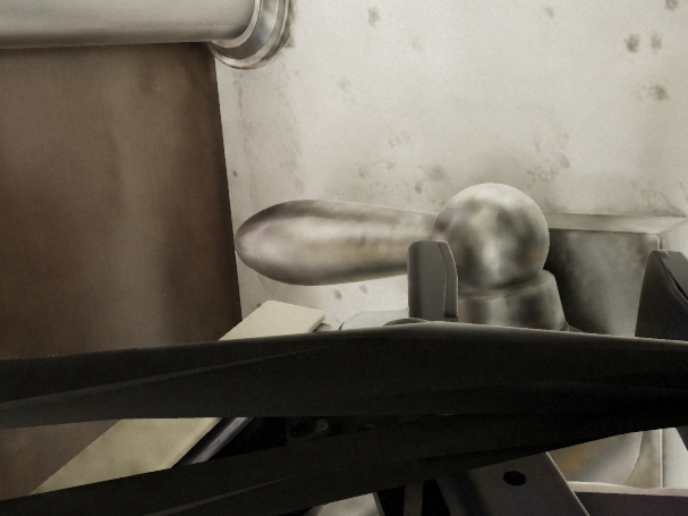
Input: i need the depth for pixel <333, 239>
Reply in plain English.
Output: Close to 197 mm.
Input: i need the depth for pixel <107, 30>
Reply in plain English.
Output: Pixel <107, 30> sits about 232 mm away.
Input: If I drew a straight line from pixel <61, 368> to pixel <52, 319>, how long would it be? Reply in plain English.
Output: Estimated: 225 mm.
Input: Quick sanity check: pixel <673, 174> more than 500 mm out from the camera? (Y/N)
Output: N
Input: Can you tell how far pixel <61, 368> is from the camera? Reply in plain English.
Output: Pixel <61, 368> sits about 43 mm away.
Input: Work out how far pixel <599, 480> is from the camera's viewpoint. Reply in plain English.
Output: Estimated at 182 mm.
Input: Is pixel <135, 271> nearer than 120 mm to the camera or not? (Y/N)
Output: N
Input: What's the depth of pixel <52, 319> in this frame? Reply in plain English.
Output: 257 mm from the camera.
